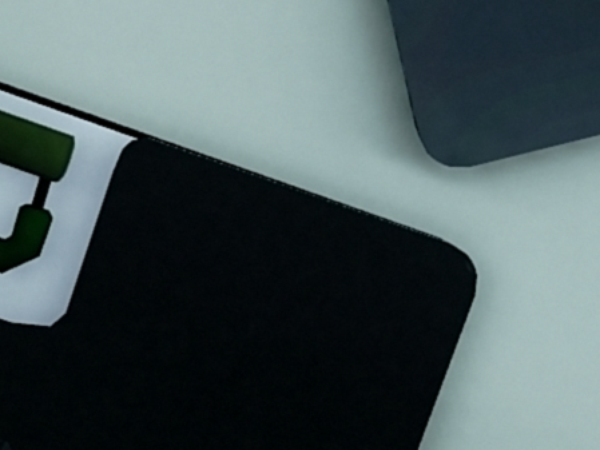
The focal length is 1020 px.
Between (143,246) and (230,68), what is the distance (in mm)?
34

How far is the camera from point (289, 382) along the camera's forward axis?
173mm

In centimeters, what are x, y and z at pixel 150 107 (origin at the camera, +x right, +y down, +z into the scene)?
(-2.6, -2.0, 17.7)

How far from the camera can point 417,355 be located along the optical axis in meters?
0.173

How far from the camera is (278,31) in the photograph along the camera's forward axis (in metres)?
0.175

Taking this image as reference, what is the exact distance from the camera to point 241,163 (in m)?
0.177

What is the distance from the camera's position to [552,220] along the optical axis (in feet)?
0.581

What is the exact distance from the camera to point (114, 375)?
6.81 inches

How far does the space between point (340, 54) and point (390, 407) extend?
0.061 m

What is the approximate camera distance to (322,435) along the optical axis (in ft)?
0.574

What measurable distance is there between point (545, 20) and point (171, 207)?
0.225 feet

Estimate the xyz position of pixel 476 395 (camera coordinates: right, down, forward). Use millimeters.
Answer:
(31, 30, 181)

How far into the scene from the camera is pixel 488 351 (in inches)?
7.08

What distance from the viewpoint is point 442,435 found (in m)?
0.181

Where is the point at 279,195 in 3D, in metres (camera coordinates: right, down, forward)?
(-0.003, -0.005, 0.169)
